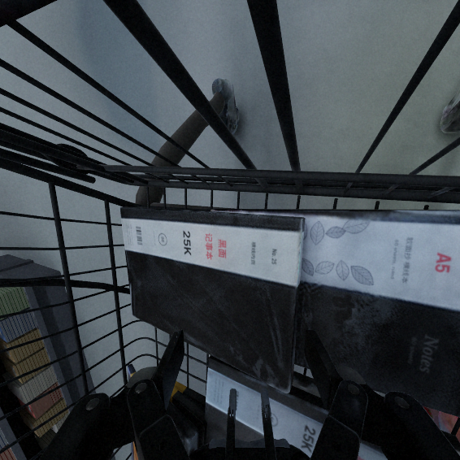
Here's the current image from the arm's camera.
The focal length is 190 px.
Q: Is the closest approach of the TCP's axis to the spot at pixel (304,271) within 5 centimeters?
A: No.
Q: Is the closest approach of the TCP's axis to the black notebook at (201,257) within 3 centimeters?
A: No.
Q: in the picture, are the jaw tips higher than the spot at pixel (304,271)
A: No.
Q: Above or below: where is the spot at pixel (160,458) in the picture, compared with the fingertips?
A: Below.
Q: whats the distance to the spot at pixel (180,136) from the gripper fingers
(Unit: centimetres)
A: 30.9 centimeters.
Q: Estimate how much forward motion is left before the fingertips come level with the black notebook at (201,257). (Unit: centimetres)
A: 4.6 centimeters.
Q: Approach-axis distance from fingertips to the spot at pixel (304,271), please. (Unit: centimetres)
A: 1.8 centimeters.
